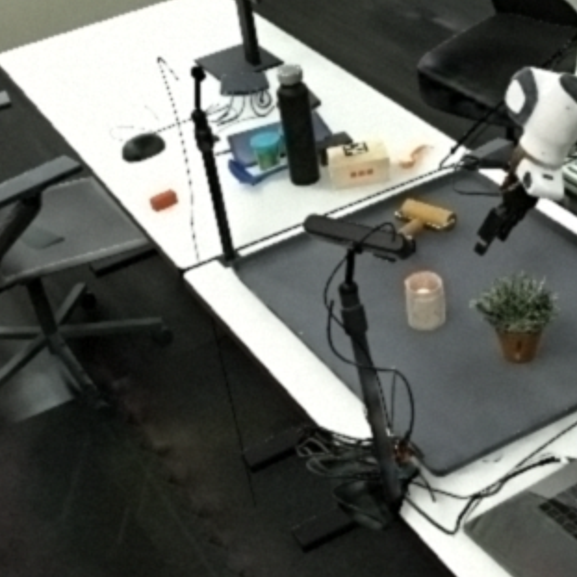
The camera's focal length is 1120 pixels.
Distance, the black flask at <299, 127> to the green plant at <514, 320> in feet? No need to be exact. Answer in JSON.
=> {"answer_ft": 3}
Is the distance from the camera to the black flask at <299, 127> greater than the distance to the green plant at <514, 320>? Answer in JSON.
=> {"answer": true}
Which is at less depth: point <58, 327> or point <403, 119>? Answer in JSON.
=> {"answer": "point <403, 119>"}
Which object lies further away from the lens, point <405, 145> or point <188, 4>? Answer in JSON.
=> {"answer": "point <188, 4>"}
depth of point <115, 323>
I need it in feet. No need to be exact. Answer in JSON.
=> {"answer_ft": 11}
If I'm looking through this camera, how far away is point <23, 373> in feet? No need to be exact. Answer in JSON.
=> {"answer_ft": 12}
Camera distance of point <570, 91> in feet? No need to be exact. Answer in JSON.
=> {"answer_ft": 6}
